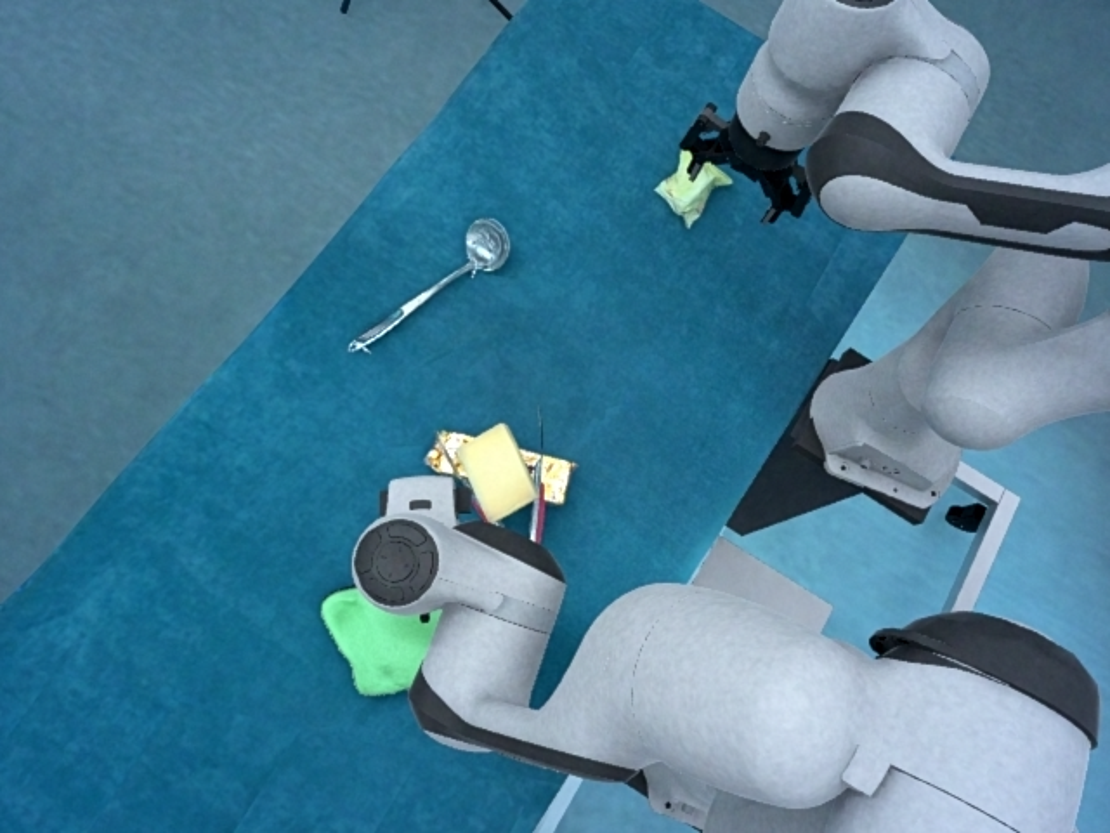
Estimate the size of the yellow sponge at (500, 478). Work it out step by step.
True size: about 10.4 cm
Opposite edges: (480, 434), (515, 510)
Size in the image = sqrt((515 - 480)^2 + (510 - 434)^2) = 84 px
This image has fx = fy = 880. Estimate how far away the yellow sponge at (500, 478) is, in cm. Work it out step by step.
Depth = focal length * true size / size in the image = 880 * 10.4 / 84 = 109.0 cm
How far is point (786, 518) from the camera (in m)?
1.543
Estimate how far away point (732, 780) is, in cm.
47.0
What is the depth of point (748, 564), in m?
1.767
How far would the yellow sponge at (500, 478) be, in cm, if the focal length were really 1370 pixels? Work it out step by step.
Depth = focal length * true size / size in the image = 1370 * 10.4 / 84 = 169.6 cm
